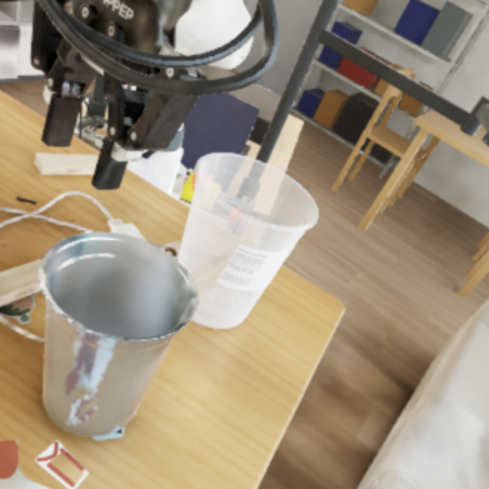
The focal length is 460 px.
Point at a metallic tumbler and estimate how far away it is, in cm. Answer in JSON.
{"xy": [104, 356], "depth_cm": 26.4}
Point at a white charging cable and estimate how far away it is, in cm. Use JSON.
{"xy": [111, 221], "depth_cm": 49.2}
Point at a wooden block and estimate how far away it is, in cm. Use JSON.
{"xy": [43, 162], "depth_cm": 53.2}
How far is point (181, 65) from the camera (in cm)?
21.1
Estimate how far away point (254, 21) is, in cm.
22.5
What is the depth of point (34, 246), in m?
0.450
